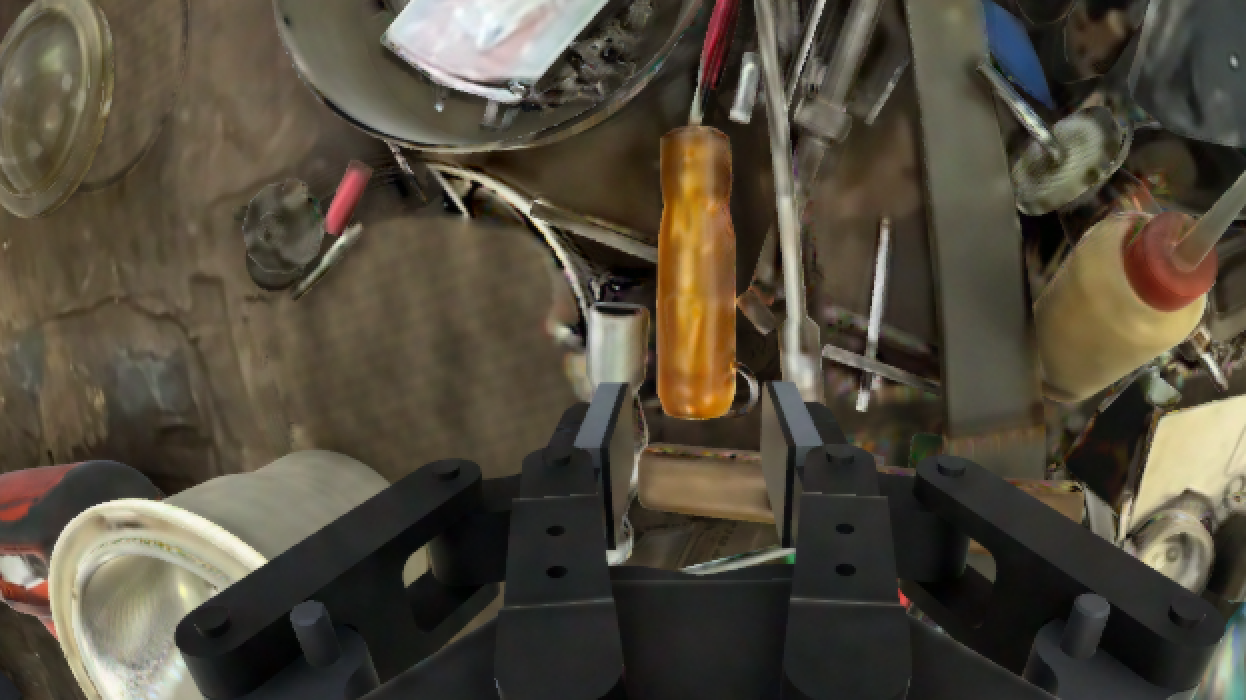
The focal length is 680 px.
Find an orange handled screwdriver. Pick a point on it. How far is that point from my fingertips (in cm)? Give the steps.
Where the fingertips would meet: pixel (697, 432), depth ≈ 15.3 cm
Orange handled screwdriver: pixel (699, 373), depth ≈ 21.0 cm
Forward = object depth - fingertip depth = 21.0 - 15.3 = 5.7 cm
Right of the fingertips ≈ 0.0 cm
Down from the fingertips ≈ -1.1 cm
Total distance = √(forward² + right² + down²) = √(5.7² + 0.0² + (-1.1)²) = 5.8 cm
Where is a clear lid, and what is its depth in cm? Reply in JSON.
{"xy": [47, 131], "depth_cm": 18.8}
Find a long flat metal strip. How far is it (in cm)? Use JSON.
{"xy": [1007, 435], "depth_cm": 21.1}
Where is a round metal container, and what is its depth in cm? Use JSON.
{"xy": [337, 55], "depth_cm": 19.1}
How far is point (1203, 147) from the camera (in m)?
0.192
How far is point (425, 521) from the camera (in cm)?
9.4
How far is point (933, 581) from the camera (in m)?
0.108
